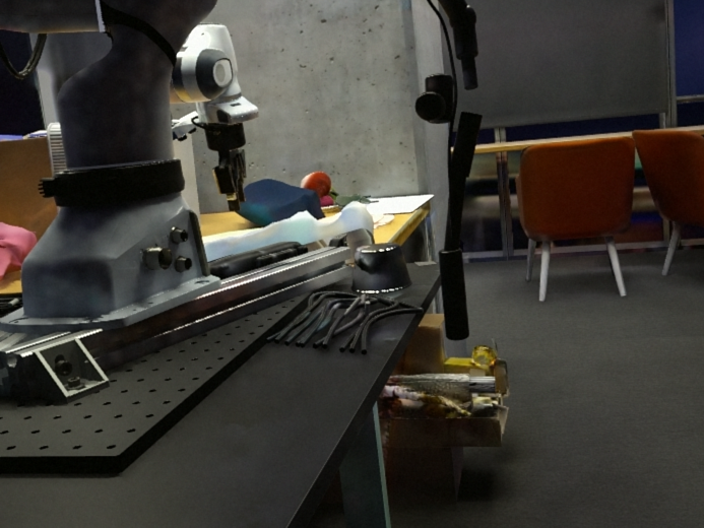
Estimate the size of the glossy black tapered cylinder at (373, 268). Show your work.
Physical span: about 6.8 cm
Opposite edges: (353, 271), (406, 264)
Span in pixels = sqrt((406 - 353)^2 + (271 - 264)^2) = 53 px
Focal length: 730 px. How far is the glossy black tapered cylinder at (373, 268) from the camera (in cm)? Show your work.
Depth = focal length * physical span / span in pixels = 730 * 6.8 / 53 = 93.7 cm
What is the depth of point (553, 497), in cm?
180.0
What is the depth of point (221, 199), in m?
2.136
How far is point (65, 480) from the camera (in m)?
0.470
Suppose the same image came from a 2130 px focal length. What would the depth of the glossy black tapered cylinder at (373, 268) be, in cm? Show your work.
Depth = focal length * physical span / span in pixels = 2130 * 6.8 / 53 = 273.3 cm
